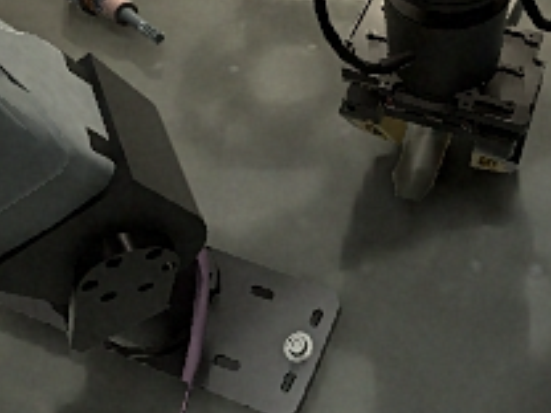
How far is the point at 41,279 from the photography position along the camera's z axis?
0.21 metres

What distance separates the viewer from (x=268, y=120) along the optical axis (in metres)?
0.38

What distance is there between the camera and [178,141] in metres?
0.39

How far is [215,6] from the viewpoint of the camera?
452 mm

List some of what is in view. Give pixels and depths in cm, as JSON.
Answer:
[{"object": "screwdriver", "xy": [422, 176], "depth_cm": 30.7}]

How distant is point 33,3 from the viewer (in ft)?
1.64

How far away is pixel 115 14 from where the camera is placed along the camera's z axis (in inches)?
17.10

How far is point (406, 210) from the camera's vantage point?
1.070 feet
